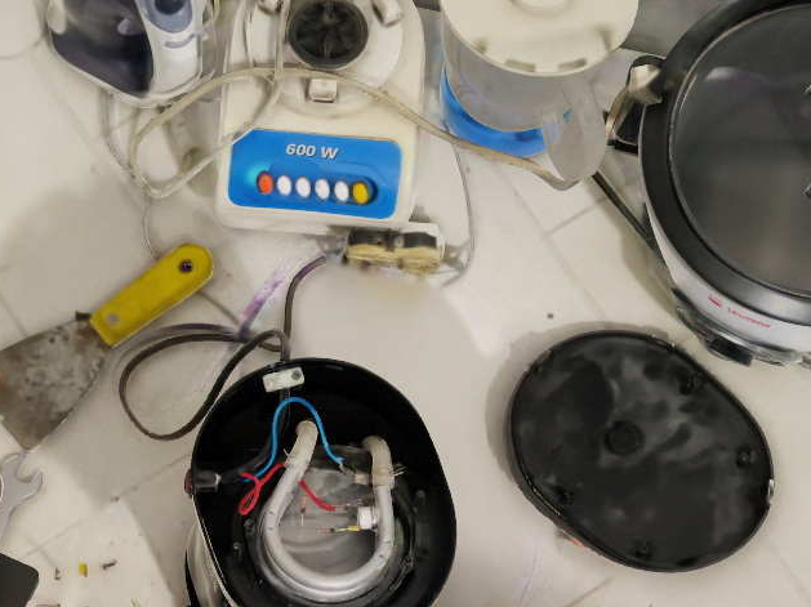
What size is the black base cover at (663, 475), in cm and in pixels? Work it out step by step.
Actual span ≈ 20.0 cm
Edges: (531, 362), (744, 545)
Span in the image = √((744 − 531)² + (545 − 362)²) = 281 px
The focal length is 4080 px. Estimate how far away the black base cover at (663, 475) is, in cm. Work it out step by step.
Depth = focal length × actual span / span in the image = 4080 × 20.0 / 281 = 290.4 cm
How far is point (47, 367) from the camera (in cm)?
291.8
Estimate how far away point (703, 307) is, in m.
2.841
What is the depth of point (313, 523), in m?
2.680
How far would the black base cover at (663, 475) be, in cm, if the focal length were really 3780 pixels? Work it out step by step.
Depth = focal length × actual span / span in the image = 3780 × 20.0 / 281 = 269.0 cm
